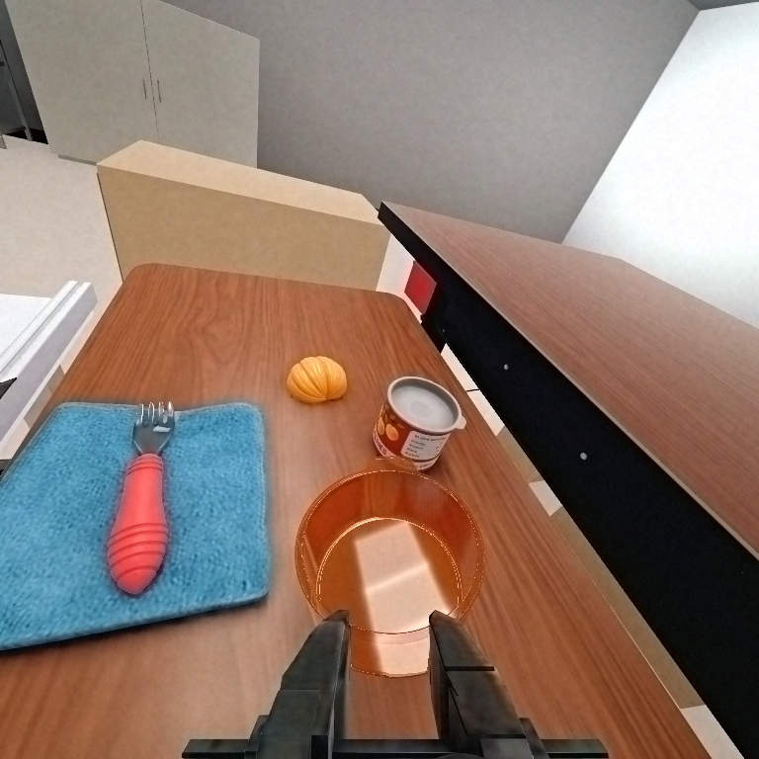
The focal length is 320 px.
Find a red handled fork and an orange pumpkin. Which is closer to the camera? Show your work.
Red handled fork: pixel (139, 552), depth: about 16.1 cm
Orange pumpkin: pixel (319, 378), depth: about 30.4 cm
Depths: 16.1 < 30.4
Closer: red handled fork
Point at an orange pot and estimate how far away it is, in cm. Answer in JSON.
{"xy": [419, 539], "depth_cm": 18.7}
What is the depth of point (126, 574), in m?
0.156
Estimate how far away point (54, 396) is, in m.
0.245
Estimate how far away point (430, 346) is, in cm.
45.9
